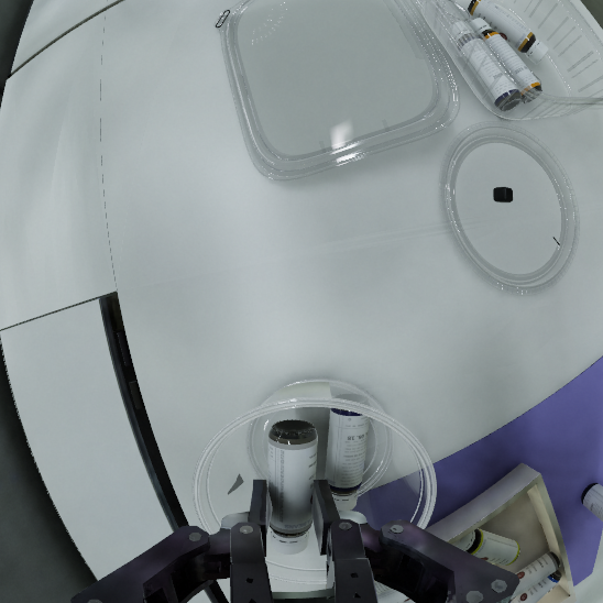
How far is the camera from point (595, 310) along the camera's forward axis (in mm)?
184

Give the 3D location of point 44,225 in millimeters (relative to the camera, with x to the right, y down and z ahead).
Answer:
(-224, -65, 213)

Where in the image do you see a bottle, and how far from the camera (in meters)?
(293, 513), 0.137 meters

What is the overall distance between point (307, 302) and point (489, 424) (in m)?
0.16

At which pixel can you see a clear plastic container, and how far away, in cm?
(299, 76), 17.9 cm

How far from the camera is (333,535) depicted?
3.83 inches

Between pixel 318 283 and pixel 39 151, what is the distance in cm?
29.4

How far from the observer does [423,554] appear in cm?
8.2

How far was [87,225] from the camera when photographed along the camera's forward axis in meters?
0.21

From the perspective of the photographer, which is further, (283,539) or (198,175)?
(198,175)

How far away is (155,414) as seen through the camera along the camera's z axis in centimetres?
20.8

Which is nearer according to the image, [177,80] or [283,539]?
[283,539]

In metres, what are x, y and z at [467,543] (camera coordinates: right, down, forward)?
(0.125, 0.177, 0.169)

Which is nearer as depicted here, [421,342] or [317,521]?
[317,521]

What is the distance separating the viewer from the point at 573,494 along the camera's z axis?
0.19 metres

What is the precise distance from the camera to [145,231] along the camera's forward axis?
0.21 m

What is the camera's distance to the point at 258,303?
0.20m

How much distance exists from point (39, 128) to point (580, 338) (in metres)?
0.52

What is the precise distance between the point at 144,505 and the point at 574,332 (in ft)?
1.22

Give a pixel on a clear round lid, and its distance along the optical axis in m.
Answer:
[471,170], 0.187 m
